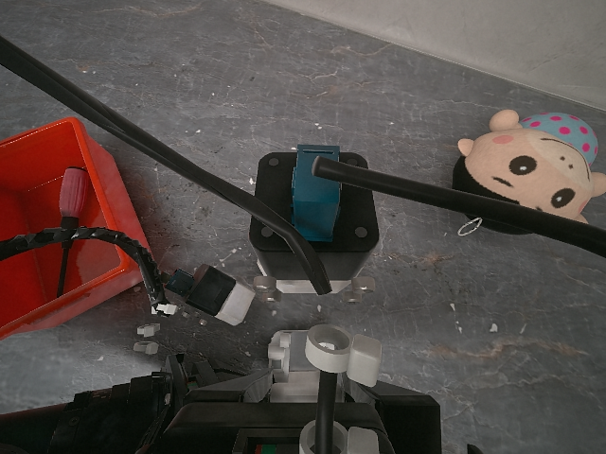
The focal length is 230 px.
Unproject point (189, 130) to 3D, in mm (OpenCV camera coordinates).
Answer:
(-161, -137, 326)

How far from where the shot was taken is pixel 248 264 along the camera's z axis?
0.27 metres

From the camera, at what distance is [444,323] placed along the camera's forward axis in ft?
0.84

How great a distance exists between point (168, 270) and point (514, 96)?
0.56m

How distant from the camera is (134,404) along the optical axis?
5.61 inches

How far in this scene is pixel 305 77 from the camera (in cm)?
36.2

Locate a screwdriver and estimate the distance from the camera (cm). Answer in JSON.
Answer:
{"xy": [73, 178], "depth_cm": 27.1}

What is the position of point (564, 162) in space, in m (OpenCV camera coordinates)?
(0.241, -0.060, 0.210)

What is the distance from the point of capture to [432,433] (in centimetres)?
8.0

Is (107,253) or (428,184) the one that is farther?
(107,253)

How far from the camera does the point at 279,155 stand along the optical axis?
0.215 feet

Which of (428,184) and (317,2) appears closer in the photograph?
(428,184)

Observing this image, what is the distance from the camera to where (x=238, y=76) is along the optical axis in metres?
0.36

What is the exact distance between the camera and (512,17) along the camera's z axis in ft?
1.10

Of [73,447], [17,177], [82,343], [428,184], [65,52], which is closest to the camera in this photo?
[428,184]

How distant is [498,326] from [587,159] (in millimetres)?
210

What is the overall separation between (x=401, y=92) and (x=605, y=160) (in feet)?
1.00

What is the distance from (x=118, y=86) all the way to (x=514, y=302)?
610 millimetres
